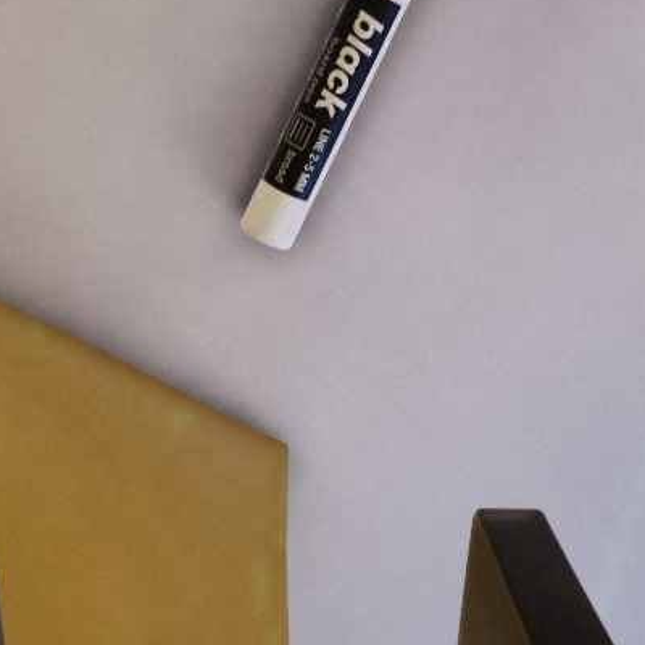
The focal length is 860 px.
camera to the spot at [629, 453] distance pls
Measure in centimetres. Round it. The depth is 34 centimetres.
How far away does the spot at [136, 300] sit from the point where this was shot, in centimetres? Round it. The camera is 30 centimetres from the spot at [136, 300].
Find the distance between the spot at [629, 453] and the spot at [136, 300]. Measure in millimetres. 193 millimetres or so.
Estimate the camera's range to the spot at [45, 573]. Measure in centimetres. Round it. About 20 centimetres from the camera.
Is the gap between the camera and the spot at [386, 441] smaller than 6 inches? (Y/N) N
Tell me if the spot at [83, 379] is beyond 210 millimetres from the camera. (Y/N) Y
